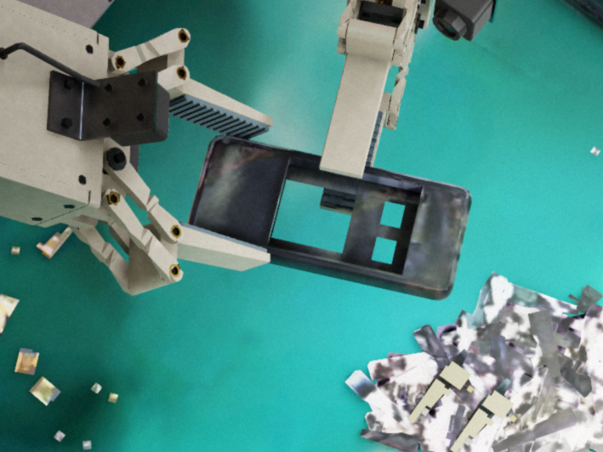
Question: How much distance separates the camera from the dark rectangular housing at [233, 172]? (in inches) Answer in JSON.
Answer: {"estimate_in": 36.1}

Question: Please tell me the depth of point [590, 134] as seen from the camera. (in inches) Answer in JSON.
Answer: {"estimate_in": 44.5}

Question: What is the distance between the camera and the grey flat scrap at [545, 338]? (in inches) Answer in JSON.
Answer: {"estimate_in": 42.7}

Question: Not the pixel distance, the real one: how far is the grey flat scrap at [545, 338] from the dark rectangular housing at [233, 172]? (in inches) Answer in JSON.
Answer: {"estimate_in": 10.1}

